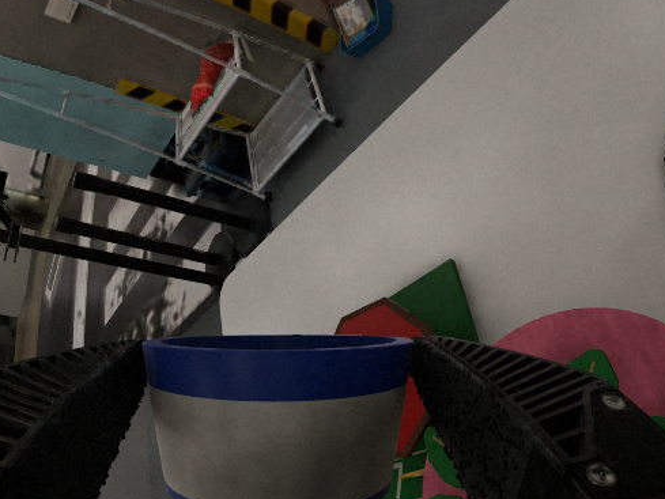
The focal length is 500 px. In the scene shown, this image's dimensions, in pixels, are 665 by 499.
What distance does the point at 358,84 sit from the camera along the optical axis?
1970mm

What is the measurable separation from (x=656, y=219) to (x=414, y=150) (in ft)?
0.87

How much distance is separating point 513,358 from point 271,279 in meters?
0.58

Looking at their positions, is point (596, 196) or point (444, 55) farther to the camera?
point (444, 55)

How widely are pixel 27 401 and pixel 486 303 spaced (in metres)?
0.39

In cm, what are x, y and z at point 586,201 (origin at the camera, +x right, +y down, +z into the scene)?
(19.8, -3.7, 35.8)

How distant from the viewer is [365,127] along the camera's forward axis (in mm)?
1882

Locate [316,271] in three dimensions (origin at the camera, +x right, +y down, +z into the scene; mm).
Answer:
(-20, 26, 604)

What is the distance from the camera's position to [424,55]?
5.560 feet

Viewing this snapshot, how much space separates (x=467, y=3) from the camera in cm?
157.0

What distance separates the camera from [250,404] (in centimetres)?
9.3

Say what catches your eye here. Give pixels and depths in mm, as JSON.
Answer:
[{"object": "blue bin", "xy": [384, 21], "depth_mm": 1852}, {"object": "rack", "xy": [306, 123], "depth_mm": 2057}, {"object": "red elongated bag", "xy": [211, 68], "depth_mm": 1853}]

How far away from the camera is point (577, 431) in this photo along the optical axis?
0.239 ft

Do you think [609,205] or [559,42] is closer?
[609,205]

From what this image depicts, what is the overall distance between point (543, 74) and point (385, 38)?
163.4cm

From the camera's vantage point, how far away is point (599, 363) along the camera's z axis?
186mm

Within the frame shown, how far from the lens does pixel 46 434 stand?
0.222ft
